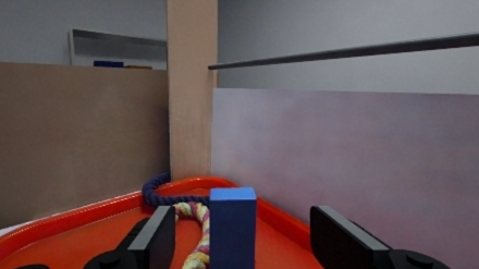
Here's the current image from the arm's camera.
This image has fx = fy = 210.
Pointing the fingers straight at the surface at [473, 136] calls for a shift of 6.3 inches right and 1.5 inches up.
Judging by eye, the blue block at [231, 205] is 5.1 inches from the camera.
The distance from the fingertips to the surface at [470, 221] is 6.8 inches.
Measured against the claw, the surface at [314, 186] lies right.
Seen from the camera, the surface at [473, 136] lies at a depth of 5.6 inches.
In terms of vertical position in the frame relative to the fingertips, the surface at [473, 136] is further up.
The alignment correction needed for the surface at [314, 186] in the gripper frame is 3.8 inches right and 0.9 inches down.
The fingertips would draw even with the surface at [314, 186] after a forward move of 5.6 inches.
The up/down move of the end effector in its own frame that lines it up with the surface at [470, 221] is 0.8 inches down.
